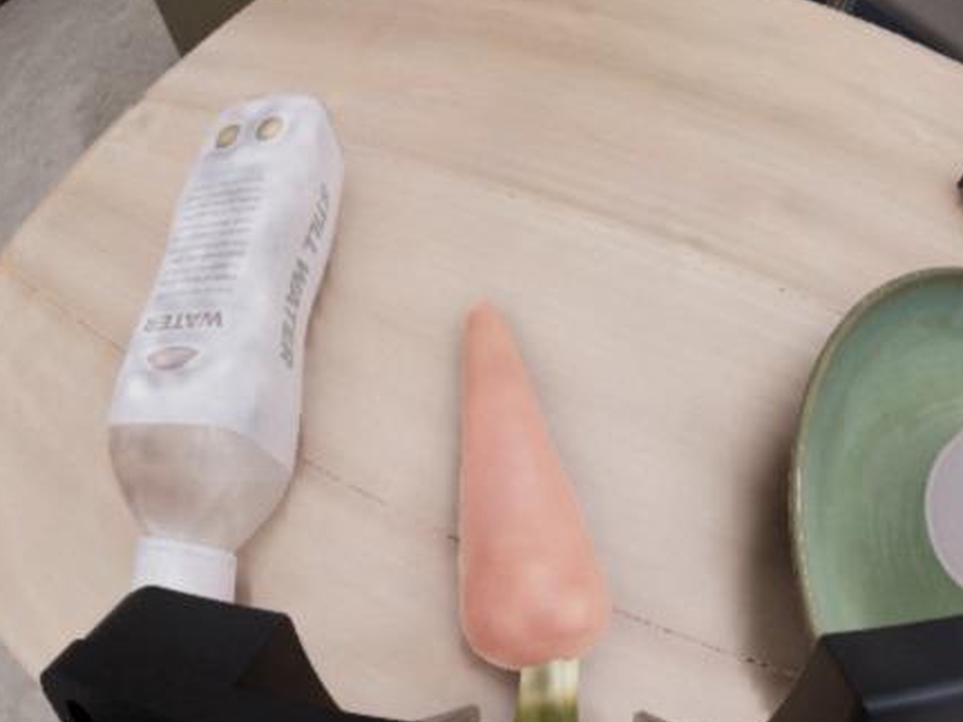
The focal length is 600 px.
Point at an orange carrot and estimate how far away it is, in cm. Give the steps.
Pixel: (517, 492)
Edges: (460, 520), (580, 515)
Size in the image = sqrt((580 - 460)^2 + (520 - 515)^2) = 120 px
Actual size ≈ 3.5 cm
Distance from the camera = focal length * actual size / size in the image = 600 * 3.5 / 120 = 17.5 cm
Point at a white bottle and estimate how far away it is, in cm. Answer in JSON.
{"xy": [246, 327], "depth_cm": 17.3}
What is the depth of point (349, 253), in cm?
25.2
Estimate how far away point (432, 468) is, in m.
0.20
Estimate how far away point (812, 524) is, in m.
0.16
